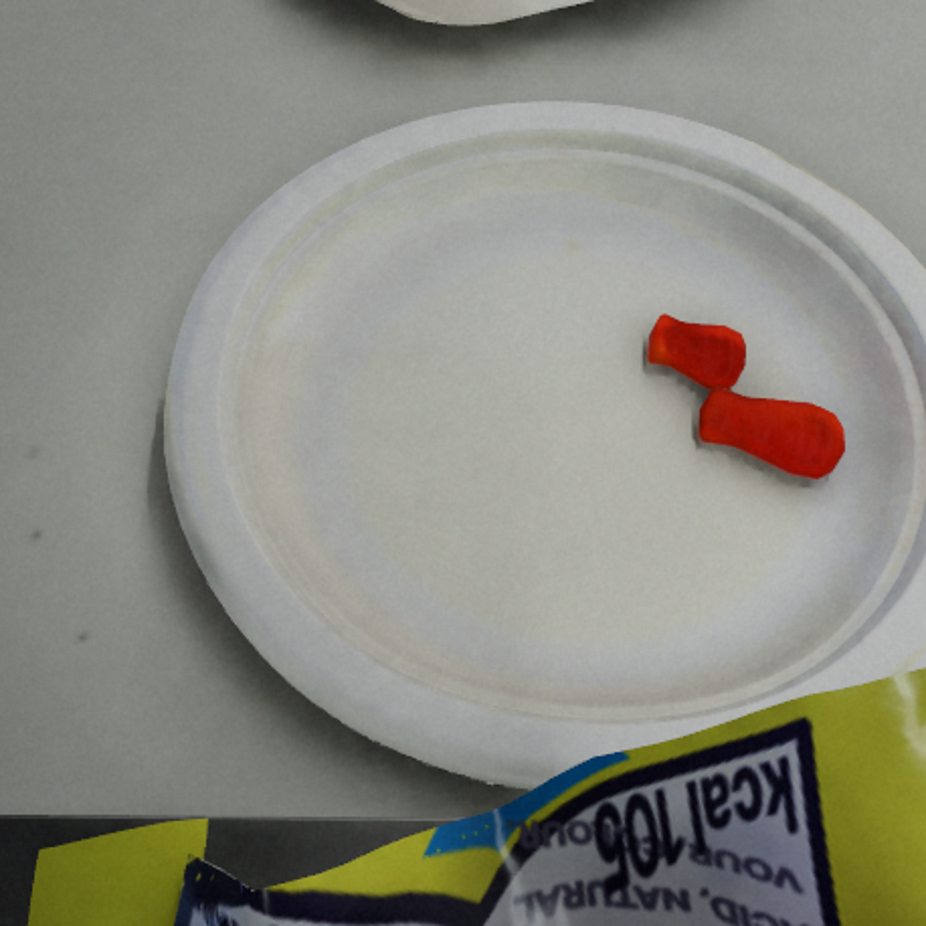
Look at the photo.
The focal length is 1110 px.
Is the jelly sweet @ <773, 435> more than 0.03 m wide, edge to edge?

no

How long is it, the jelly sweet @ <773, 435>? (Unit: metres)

0.027 m

